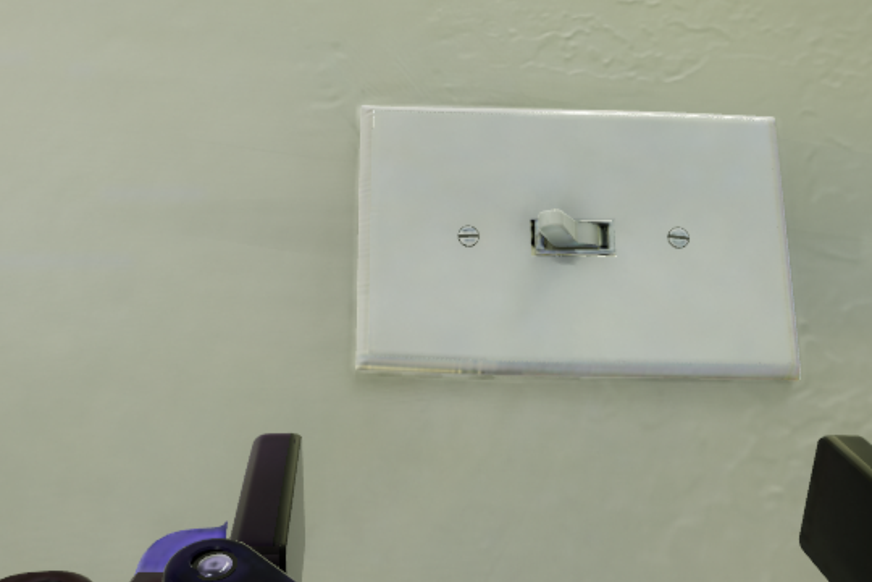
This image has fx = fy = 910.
Depth of the light switch plate near [430, 204] from the viewer in mm?
262 mm
Wider than 50 mm? I mean the light switch plate near [430, 204].
Yes
distance from camera to the light switch toggle near [574, 236] in mm?
259 mm
Compute the real length of the light switch plate near [430, 204]. I need it in mm.
123 mm
